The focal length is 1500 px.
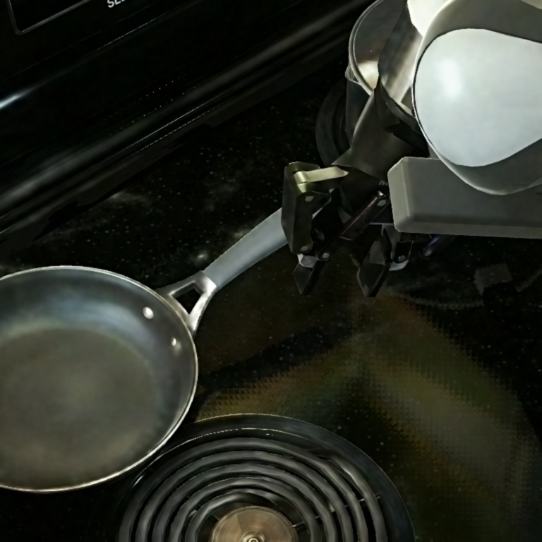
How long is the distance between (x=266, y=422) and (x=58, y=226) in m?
0.28

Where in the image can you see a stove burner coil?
(238, 521)

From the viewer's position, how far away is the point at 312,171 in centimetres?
92.3

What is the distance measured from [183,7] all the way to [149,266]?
0.830 feet

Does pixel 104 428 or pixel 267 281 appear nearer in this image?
pixel 104 428

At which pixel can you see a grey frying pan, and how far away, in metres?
(73, 389), 1.145 metres

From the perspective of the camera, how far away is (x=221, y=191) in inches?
51.82

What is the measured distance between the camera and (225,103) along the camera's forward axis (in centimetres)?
139.2

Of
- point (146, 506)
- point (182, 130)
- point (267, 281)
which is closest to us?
point (146, 506)

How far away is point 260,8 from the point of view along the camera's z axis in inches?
55.91

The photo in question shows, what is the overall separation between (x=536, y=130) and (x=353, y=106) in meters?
0.60

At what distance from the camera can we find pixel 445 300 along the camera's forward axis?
123.0cm

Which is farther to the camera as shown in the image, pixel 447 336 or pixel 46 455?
pixel 447 336

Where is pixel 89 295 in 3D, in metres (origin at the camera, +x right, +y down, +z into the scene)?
(-0.144, 0.019, 1.186)

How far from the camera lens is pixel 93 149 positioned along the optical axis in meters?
1.34

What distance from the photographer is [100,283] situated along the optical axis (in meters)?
1.18

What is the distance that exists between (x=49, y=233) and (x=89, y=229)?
0.111 feet

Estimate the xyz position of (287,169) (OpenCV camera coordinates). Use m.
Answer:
(0.010, -0.063, 0.924)

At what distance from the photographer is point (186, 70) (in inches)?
54.55
